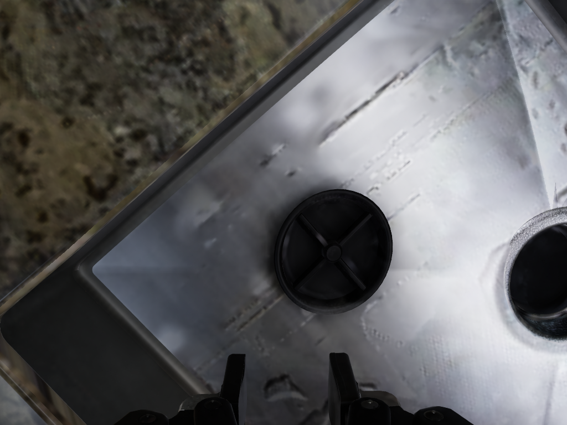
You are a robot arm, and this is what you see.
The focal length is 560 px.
Q1. The sink stopper located at (344, 233): more than 20 centimetres from the lens or not? Reply YES or NO.
A1. YES

Q2. What's the depth to the spot at (534, 96) in centimeters? Digits only.
A2. 41.8

Q3. Checking: how far is the spot at (486, 42) from my camera right now in centimeters? Digits only.
A3. 41.0

Q4. The spot at (267, 345) or the spot at (194, 27), farther from camera?
A4. spot at (267, 345)

Q5. Which one's further back, the spot at (179, 202) or the spot at (80, 182)?
A5. spot at (179, 202)

Q6. what depth is the spot at (166, 162) at
Give it in centimeters. Digits only.
A6. 25.7

